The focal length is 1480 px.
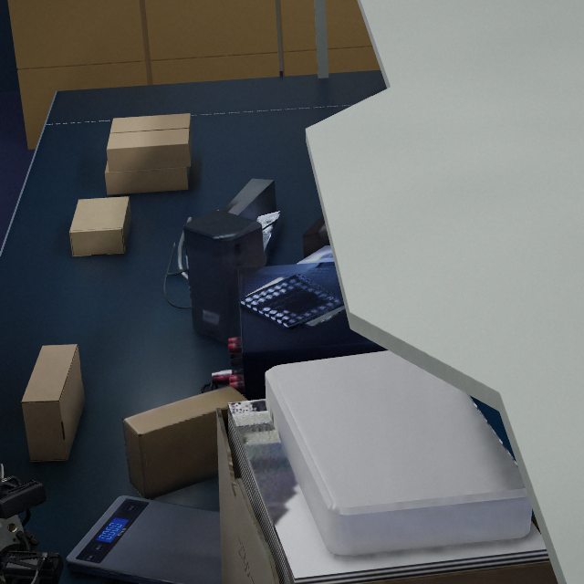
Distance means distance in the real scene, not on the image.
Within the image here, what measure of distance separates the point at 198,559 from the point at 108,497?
253mm

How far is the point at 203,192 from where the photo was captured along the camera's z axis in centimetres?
339.4

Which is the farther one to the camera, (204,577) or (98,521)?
(98,521)

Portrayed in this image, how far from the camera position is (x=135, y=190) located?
3.40 m

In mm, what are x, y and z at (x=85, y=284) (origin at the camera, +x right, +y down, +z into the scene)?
(-413, -16, 2963)

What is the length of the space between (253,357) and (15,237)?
1.07 metres

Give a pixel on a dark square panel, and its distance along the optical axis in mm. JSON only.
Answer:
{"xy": [295, 296], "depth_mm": 2456}

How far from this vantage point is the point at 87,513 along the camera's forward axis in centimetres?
220.7

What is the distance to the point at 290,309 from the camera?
2409 mm

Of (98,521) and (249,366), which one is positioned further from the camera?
(249,366)

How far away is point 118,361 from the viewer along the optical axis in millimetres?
2648

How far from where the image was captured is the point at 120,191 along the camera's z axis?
11.168 feet

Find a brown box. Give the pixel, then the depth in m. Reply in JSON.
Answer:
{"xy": [62, 392], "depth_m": 2.328}

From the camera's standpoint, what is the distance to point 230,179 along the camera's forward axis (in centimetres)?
346.0

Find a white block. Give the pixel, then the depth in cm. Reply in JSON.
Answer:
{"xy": [452, 478], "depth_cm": 154.7}

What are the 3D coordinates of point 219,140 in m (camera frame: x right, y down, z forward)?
(-0.182, -0.378, 3.712)

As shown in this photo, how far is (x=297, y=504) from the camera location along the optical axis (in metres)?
1.63

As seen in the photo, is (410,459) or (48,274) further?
(48,274)

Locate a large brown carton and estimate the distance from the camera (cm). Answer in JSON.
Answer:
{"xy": [246, 544], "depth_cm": 166.8}

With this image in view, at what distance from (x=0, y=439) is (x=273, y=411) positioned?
2.628 ft

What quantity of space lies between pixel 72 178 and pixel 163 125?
254mm
